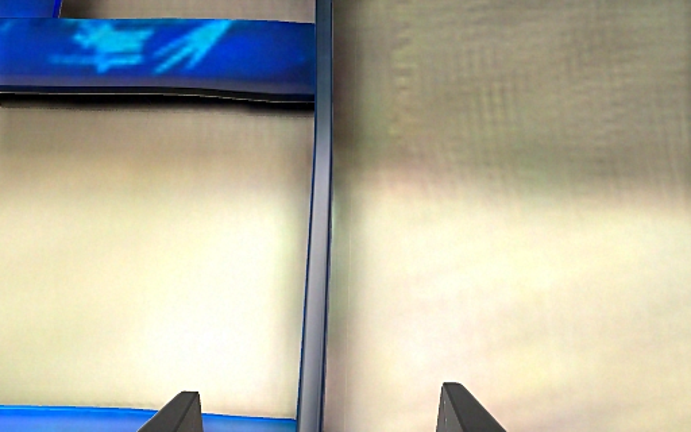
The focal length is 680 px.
the surface at (153, 0) or the surface at (136, 83) closer to end-of-arm tool: The surface at (136, 83).
TCP lateral offset to the surface at (477, 42): Right: 43mm.
Image vertical correction to aim the gripper at the surface at (477, 42): Up.
forward gap from fingertips along the gripper's pointing direction to the surface at (477, 42): 120mm.
